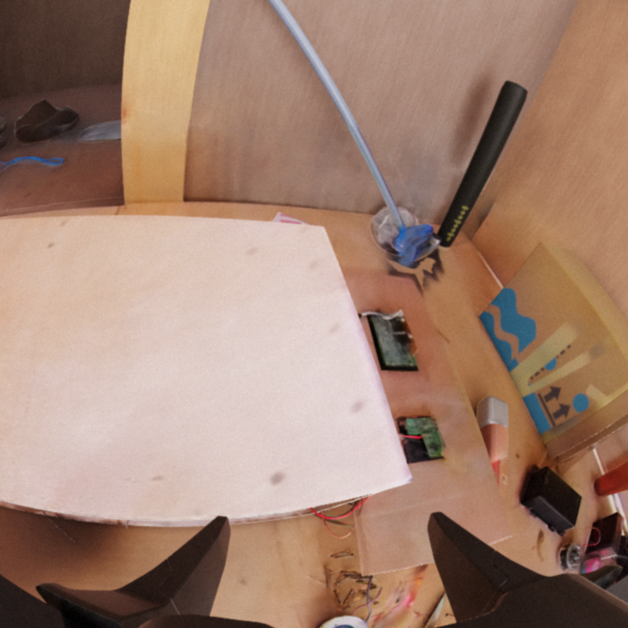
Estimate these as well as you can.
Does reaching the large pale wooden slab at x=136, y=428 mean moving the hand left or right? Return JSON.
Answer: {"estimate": "left"}
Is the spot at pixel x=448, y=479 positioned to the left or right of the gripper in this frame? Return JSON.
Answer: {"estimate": "right"}
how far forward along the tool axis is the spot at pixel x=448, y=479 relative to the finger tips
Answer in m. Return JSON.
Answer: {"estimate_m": 0.281}
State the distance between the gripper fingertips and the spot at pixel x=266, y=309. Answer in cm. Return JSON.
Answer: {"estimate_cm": 20.6}
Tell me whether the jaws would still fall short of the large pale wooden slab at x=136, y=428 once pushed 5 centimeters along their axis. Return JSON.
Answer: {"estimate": true}
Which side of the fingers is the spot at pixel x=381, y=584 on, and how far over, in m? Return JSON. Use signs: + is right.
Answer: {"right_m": 0.092}
